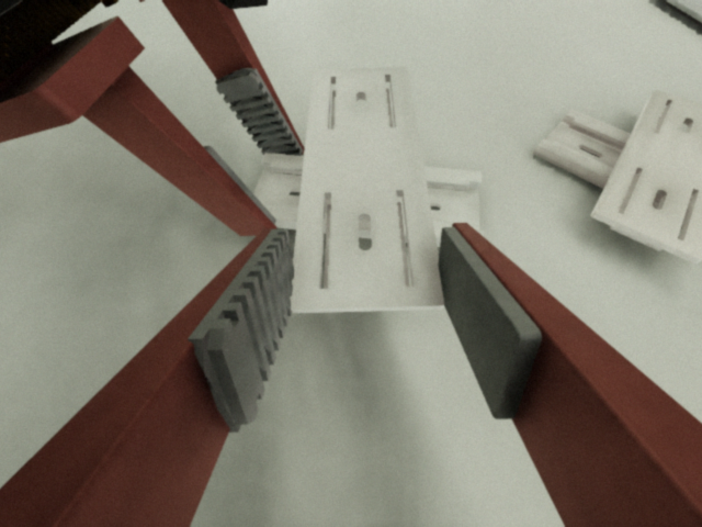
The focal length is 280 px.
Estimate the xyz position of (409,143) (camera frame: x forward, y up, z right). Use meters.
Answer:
(0.099, 0.042, 0.021)

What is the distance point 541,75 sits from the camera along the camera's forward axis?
19.2 centimetres

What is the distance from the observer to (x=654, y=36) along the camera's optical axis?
0.206 metres

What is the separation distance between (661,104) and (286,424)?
0.245 meters

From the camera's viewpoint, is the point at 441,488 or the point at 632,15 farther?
the point at 632,15

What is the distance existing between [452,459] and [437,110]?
0.187 m

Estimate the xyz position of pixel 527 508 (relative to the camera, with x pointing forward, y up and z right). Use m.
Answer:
(0.088, -0.078, 0.056)

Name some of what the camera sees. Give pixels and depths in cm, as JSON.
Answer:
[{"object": "white slotted plate", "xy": [351, 164], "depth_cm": 9.6}]

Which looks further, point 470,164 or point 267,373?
point 470,164

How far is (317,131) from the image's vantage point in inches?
4.13

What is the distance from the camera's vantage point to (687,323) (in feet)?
0.360

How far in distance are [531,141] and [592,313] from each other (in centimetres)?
10.4

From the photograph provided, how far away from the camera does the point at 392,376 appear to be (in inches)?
4.29

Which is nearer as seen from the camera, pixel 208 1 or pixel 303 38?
pixel 208 1

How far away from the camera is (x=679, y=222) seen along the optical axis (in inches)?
4.51

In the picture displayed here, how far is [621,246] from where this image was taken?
0.419 ft

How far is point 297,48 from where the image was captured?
226 millimetres
